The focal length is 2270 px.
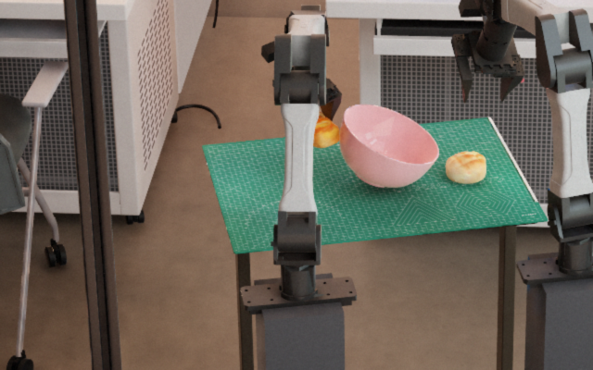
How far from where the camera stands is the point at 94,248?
117.56 inches

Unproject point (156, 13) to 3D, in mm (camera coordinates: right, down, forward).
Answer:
(-366, -448, 5925)

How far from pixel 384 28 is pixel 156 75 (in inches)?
38.12

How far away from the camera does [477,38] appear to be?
427.8 centimetres

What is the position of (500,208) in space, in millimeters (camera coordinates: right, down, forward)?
(390, 45, 4335)

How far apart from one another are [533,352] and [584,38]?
606 mm

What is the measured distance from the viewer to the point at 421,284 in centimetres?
552.2

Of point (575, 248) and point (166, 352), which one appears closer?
point (575, 248)

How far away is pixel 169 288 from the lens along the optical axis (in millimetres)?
5534

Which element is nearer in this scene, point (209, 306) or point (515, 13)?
point (515, 13)

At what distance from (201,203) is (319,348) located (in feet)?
6.444

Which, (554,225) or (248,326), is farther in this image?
(248,326)

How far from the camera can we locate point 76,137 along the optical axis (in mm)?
2906

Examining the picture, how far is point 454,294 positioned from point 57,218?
42.51 inches

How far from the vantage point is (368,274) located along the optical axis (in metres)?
5.571

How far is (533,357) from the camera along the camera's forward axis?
13.613 ft

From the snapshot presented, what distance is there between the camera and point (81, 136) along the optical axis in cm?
290.6
